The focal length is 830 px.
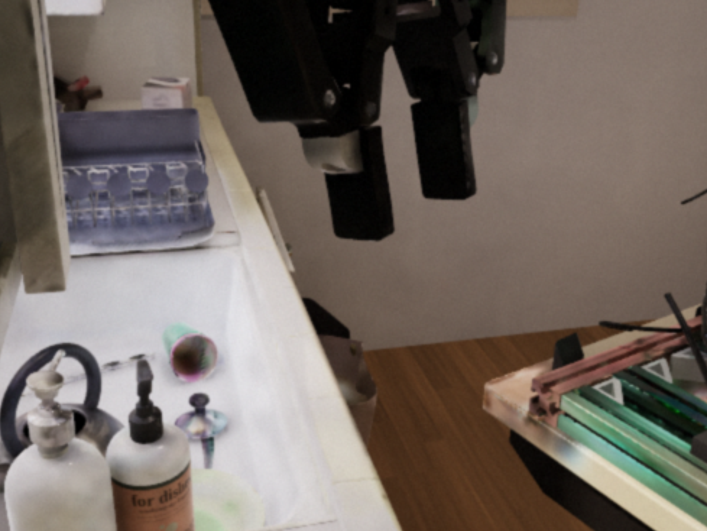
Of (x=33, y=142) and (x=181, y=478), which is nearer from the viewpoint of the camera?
(x=33, y=142)

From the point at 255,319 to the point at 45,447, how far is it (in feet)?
1.885

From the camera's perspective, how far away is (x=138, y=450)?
0.668m

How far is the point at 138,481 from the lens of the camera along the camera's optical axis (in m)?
0.664

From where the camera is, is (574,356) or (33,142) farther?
(574,356)

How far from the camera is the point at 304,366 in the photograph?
1.031m

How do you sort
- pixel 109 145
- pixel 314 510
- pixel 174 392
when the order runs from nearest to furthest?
pixel 314 510
pixel 174 392
pixel 109 145

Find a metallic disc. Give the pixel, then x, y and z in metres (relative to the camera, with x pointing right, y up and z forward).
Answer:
(193, 424), at (-0.228, -0.226, 1.196)

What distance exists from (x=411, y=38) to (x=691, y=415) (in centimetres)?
59.6

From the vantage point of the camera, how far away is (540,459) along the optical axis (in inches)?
34.08

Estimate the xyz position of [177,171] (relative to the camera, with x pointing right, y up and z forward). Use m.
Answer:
(-0.331, 0.176, 1.572)

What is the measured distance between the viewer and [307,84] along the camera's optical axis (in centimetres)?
24.0

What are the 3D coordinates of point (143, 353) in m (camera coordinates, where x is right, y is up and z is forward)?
(-0.352, -0.148, 1.413)

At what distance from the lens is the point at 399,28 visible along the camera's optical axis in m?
0.303

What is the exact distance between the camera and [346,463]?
85.4 centimetres

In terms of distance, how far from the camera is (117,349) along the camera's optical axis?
1.423m

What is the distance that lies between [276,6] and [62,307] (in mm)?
1275

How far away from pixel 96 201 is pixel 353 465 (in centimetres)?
86.4
